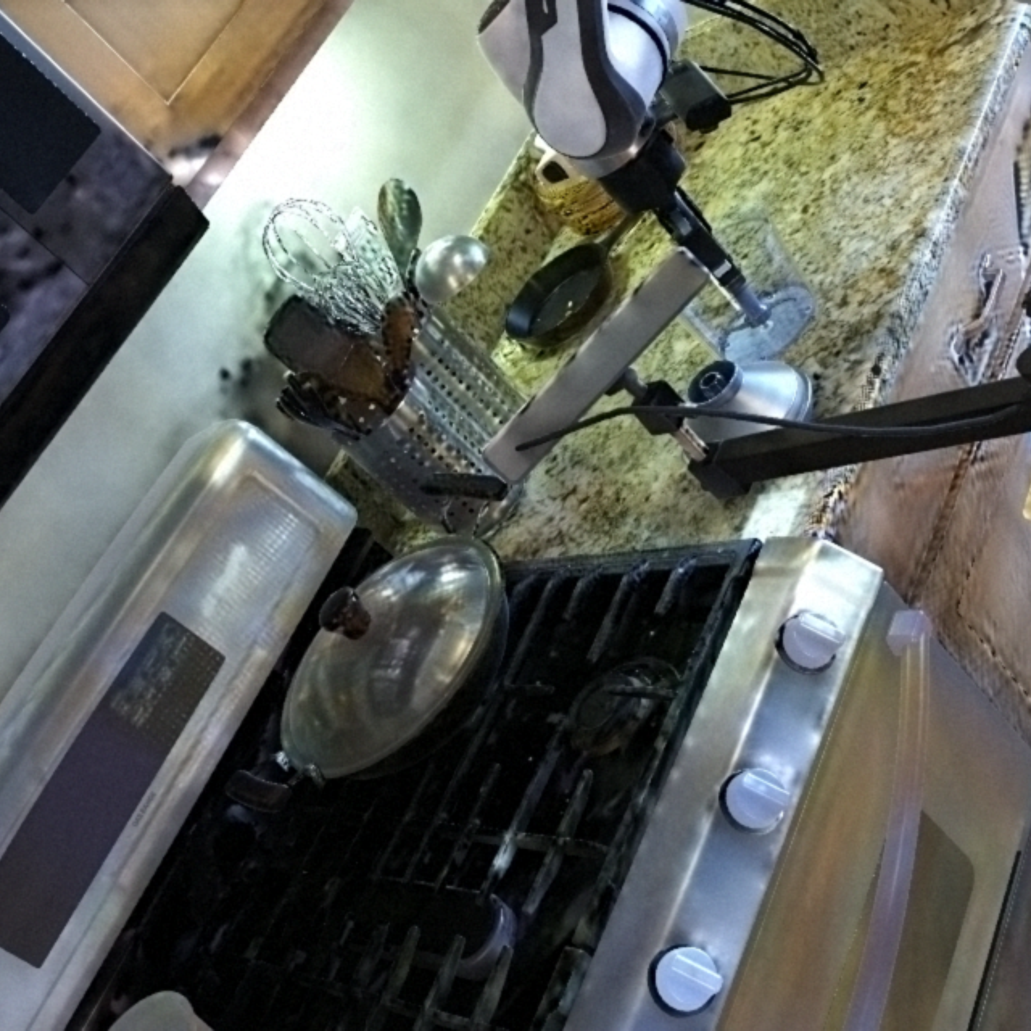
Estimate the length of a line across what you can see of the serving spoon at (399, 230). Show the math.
Actual size ~ 10.7 cm
Edges: (399, 179), (399, 272)
Size in the image = 272 - 179 = 93 px
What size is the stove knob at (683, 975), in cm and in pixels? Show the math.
Actual size ~ 4.1 cm
Edges: (665, 954), (706, 1001)
Size in the image = sqrt((706 - 665)**2 + (1001 - 954)**2) = 62 px
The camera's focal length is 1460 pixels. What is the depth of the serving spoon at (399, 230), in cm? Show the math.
Depth = focal length * actual size / size in the image = 1460 * 10.7 / 93 = 168.0 cm
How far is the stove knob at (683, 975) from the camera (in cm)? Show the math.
Depth = focal length * actual size / size in the image = 1460 * 4.1 / 62 = 96.5 cm
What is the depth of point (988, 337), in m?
1.486
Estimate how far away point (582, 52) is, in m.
1.135
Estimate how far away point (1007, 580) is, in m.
1.490
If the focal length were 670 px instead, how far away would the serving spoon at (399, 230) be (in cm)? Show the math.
Depth = focal length * actual size / size in the image = 670 * 10.7 / 93 = 77.1 cm
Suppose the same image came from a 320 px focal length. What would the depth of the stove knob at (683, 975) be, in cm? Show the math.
Depth = focal length * actual size / size in the image = 320 * 4.1 / 62 = 21.2 cm
